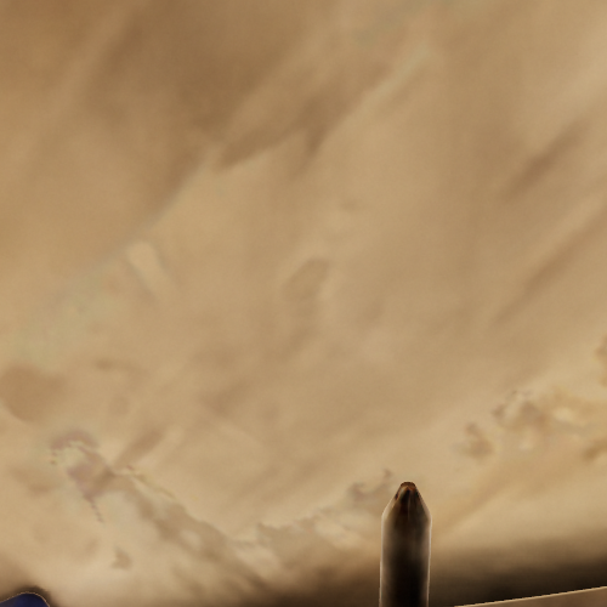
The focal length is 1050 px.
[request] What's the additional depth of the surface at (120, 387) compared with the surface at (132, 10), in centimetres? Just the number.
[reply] 2.6
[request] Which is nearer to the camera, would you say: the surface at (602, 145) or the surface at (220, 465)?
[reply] surface at (602, 145)
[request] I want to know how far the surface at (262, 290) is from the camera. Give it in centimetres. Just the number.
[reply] 13.3
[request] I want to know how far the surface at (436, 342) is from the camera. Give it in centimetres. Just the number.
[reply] 13.5
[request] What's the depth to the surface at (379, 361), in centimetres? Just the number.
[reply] 13.8
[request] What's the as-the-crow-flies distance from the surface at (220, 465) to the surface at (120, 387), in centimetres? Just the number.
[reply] 1.8
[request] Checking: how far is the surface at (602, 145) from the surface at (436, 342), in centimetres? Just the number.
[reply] 3.3
